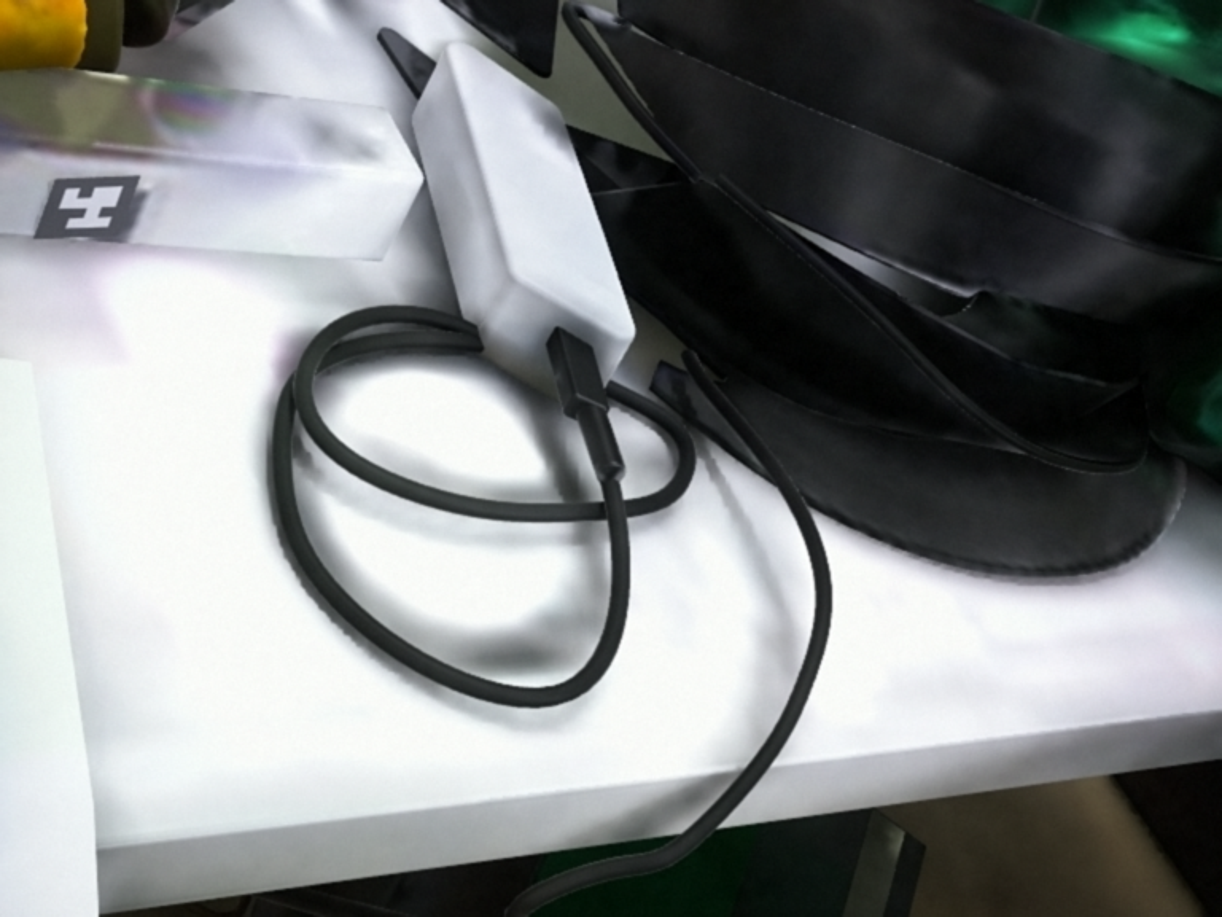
Prompt: I'm about to grab the charger at x=511, y=266. How wide is it?
A) 20mm
B) 39mm
C) 75mm
Response: B) 39mm

Prompt: Looking at this photo, what's the depth of the charger at x=511, y=266?
A) 165mm
B) 629mm
C) 322mm
D) 1230mm
Response: B) 629mm

